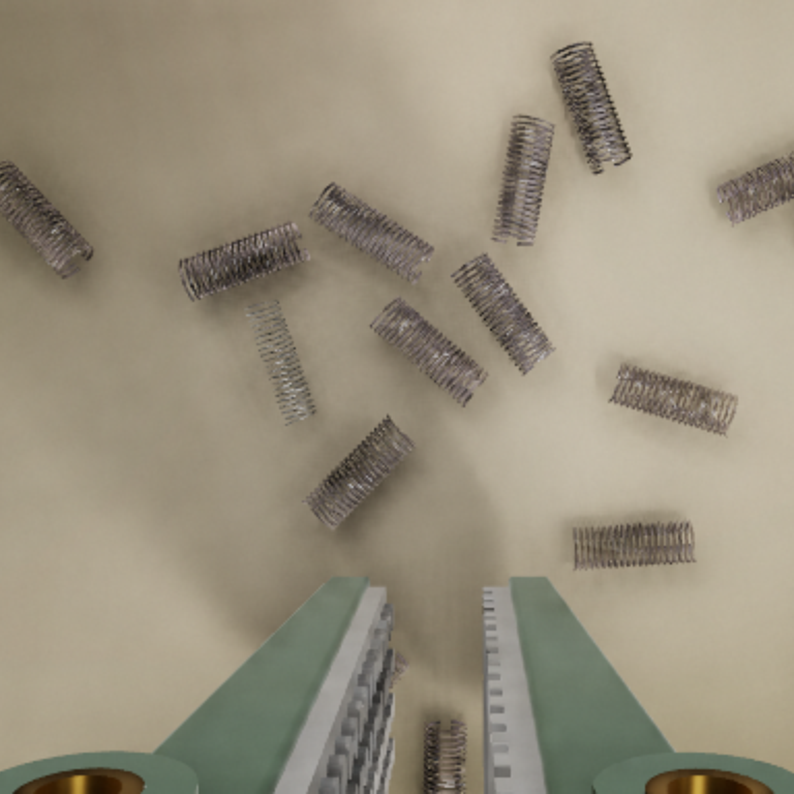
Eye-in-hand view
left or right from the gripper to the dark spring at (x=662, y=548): Right.
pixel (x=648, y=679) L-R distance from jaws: 2.7 cm to the right.
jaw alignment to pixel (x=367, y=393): 1.0 cm to the left, then 3.3 cm up.
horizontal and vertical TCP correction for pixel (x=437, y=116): 0.1 cm to the left, then 6.8 cm up.
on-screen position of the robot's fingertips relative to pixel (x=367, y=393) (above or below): Below.
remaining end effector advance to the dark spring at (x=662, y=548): 1.2 cm.
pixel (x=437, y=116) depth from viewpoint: 14.1 cm.
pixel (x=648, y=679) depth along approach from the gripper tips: 1.7 cm.
